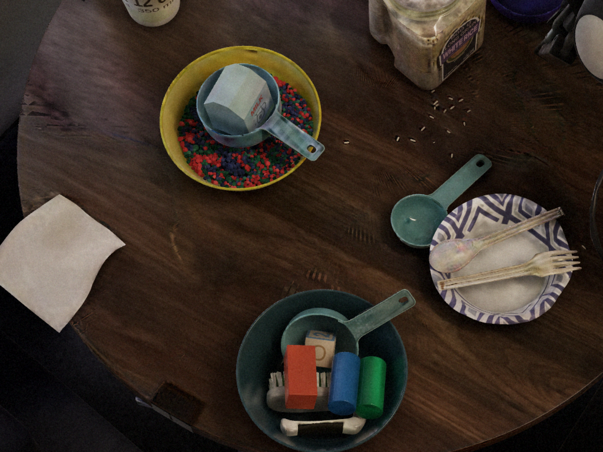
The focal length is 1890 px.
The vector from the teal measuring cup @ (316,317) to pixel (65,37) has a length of 0.46 m.
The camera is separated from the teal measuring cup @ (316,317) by 1.99 m.
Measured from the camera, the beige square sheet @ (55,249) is 2.07 m away.
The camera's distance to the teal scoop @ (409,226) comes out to 2.06 m.
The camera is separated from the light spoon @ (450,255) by 2.00 m.
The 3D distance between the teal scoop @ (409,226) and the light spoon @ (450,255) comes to 0.08 m.
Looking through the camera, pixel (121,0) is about 2.19 m away.
